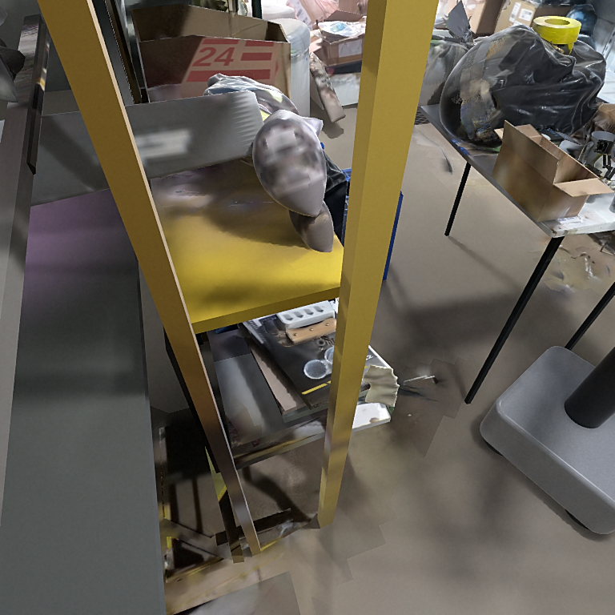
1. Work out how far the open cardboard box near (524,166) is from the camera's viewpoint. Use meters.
Approximately 1.14 m
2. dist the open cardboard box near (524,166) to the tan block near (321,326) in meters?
Approximately 0.72 m
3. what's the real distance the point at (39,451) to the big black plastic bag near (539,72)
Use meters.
Approximately 1.56 m
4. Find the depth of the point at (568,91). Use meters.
Approximately 1.27 m
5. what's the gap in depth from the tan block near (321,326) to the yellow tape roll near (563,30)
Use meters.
Approximately 0.24 m
